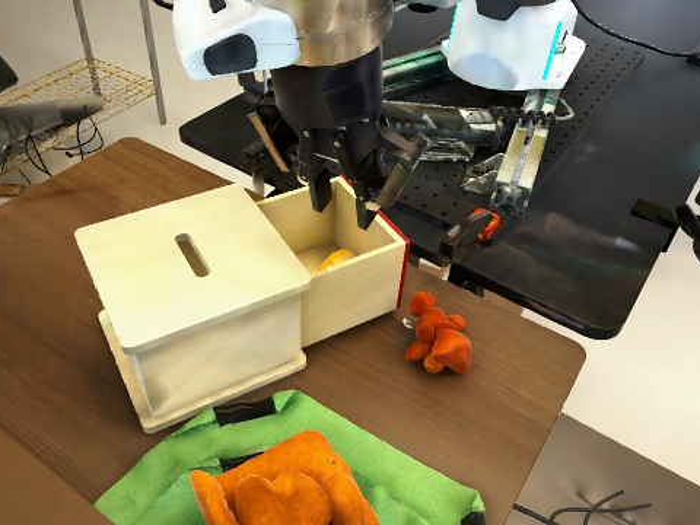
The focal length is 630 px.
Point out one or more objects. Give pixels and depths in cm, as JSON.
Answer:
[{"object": "orange plush toy", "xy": [439, 341], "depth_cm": 55.0}, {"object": "white wooden box", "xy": [181, 353], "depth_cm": 48.0}]

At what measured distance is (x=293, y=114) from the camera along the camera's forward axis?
414 mm

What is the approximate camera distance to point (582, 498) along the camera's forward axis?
1.269 m

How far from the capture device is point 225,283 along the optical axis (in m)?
0.490

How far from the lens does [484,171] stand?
0.755m

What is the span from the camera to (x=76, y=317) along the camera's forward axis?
60.1 cm

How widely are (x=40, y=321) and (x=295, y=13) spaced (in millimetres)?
415

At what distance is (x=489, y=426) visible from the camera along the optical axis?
53.7 centimetres

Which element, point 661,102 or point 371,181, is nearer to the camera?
point 371,181

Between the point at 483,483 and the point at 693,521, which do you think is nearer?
the point at 483,483

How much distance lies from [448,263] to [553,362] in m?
0.137

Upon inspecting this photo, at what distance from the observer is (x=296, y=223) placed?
63.2 centimetres

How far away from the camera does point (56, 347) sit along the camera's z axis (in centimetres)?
57.3

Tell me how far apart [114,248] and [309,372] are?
0.654 ft

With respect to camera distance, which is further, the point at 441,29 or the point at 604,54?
the point at 441,29

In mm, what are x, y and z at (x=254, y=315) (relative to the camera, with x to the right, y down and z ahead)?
(-76, 42, 498)

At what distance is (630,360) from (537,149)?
3.246 feet

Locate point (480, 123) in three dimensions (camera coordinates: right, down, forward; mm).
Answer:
(160, -171, 782)
